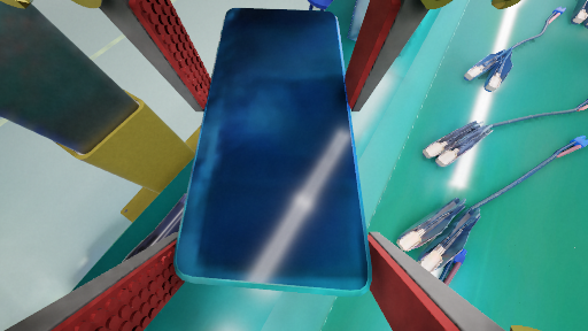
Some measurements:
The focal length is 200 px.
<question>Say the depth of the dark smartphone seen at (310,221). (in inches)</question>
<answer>The dark smartphone seen at (310,221) sits about 3.4 inches away.</answer>
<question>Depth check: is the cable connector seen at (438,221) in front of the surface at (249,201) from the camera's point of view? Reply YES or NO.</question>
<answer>NO.</answer>
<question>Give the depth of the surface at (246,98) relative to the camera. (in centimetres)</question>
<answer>Close to 11.3 centimetres.</answer>
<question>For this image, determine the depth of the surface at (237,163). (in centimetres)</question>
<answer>It's about 9.7 centimetres away.</answer>
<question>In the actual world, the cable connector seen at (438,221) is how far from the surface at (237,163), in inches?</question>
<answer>Somewhere around 13.7 inches.</answer>
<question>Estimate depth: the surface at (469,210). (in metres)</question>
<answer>Roughly 0.311 metres.</answer>
